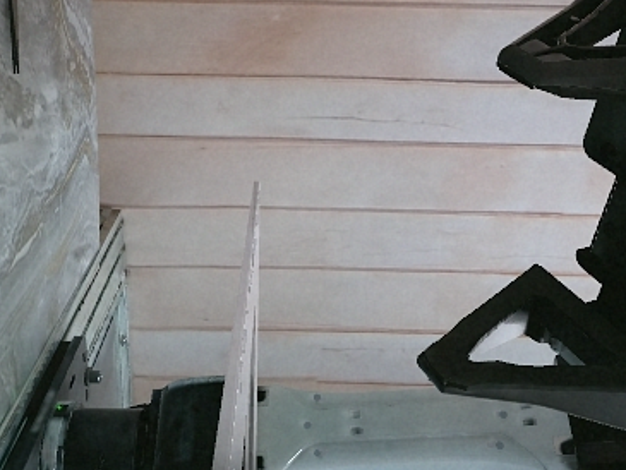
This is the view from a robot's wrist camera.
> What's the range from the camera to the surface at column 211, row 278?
That's 85.6 centimetres.
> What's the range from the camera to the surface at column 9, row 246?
That's 47.6 centimetres.
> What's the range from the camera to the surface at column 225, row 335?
That's 88.4 centimetres.
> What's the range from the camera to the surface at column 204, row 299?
That's 86.5 centimetres.
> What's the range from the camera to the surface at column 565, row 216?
That's 84.6 centimetres.
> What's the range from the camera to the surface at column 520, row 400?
That's 23.7 centimetres.
